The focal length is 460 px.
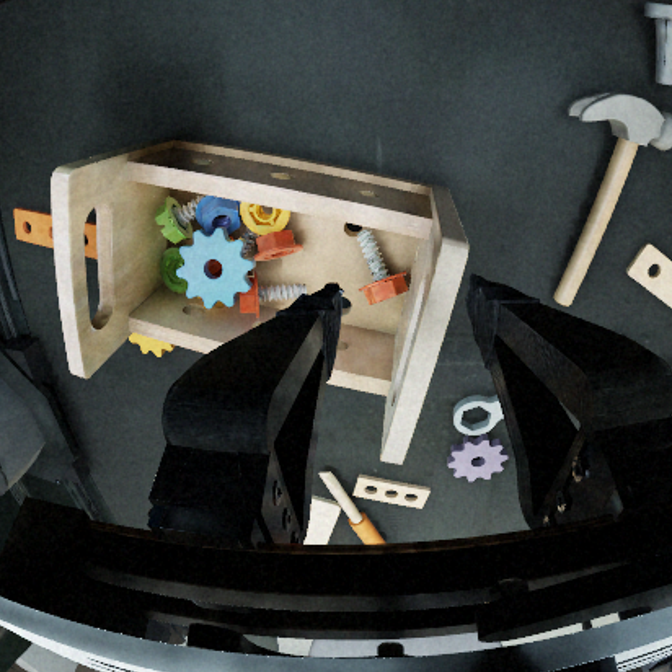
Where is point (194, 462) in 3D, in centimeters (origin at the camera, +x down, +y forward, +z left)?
(2.2, 7.7, 2.5)

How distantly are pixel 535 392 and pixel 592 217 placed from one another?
21.3 cm

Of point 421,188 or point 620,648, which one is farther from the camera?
point 421,188

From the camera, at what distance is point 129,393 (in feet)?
1.414

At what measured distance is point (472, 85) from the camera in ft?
0.823

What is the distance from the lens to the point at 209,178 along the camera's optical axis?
0.237 metres

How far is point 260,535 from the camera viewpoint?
0.072 meters

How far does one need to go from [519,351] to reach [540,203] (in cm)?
22.2

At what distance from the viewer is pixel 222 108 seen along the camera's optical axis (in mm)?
283

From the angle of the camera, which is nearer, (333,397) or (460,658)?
(460,658)

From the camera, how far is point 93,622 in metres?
0.066

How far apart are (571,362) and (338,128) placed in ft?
0.821

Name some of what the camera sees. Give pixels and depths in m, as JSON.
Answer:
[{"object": "toy hammer", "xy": [630, 132], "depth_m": 0.222}, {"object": "blue gear", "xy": [235, 260], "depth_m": 0.288}, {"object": "red plastic screw", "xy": [379, 273], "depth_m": 0.292}, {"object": "lilac gear", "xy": [491, 452], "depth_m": 0.384}, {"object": "toy peg", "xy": [671, 39], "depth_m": 0.190}]

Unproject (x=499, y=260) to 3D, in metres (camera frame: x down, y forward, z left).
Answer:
(-0.052, 0.307, -0.116)

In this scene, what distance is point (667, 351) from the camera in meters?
0.321

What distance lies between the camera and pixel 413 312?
0.240 metres

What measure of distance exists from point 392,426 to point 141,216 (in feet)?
0.668
